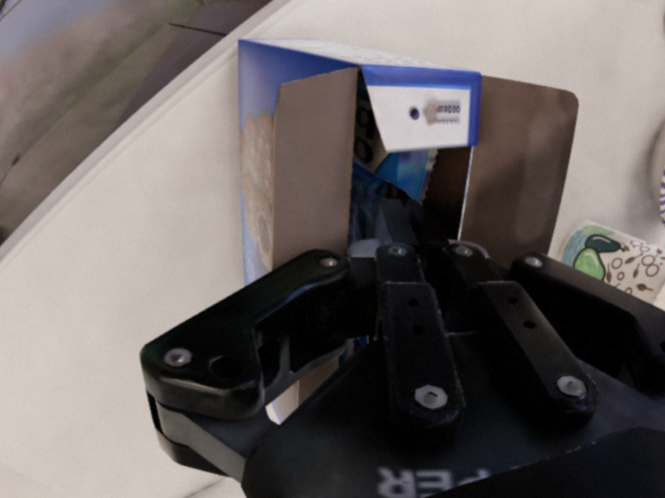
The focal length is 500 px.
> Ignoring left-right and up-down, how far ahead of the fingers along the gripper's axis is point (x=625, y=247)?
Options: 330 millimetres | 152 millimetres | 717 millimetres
152 millimetres
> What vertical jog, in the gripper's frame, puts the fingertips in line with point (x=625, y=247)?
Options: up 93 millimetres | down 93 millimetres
down 93 millimetres
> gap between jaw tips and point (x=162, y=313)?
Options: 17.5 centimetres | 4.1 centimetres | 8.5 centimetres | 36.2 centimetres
17.5 centimetres
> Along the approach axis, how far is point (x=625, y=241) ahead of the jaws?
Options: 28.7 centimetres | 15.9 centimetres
15.9 centimetres
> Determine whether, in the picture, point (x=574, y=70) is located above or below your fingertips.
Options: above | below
above
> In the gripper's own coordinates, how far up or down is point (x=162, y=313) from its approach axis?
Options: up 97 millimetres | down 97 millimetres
down 97 millimetres
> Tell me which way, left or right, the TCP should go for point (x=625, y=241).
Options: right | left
right
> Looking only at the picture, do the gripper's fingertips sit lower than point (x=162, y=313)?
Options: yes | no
no
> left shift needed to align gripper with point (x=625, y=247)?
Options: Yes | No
No
